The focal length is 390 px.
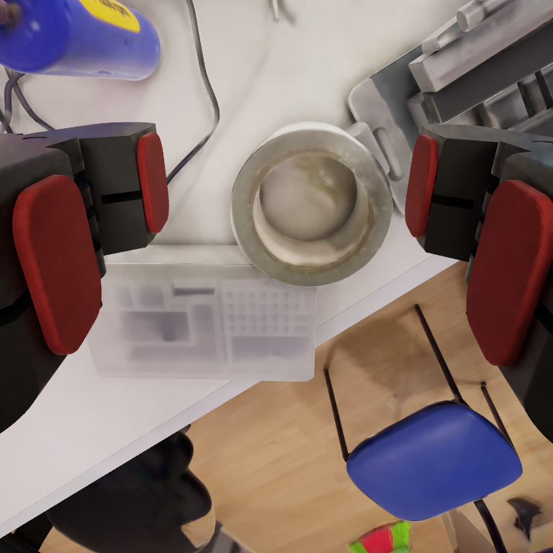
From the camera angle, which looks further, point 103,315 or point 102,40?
point 103,315

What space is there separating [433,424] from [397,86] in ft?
3.225

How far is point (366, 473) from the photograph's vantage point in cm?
111.6

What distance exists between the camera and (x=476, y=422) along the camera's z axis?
101.9 cm

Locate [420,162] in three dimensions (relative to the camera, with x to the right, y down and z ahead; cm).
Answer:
(5.1, -4.0, 13.8)

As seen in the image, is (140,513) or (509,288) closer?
(509,288)

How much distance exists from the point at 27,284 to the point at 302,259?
22.0 centimetres

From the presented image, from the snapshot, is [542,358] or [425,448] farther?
[425,448]

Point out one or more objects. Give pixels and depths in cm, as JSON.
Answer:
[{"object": "tape roll", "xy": [292, 266], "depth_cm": 26.8}, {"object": "blue chair", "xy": [417, 478], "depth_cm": 111.4}]

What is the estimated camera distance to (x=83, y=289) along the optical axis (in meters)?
0.086

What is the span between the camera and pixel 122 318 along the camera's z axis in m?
0.306

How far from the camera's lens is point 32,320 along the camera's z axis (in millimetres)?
70

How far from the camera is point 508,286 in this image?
0.072 metres

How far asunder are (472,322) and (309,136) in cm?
17.2

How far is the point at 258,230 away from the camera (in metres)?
0.266

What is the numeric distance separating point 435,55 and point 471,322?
16.4 cm

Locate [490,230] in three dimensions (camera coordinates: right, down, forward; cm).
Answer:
(4.5, -1.0, 8.3)

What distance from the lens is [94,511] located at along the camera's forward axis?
1.095 meters
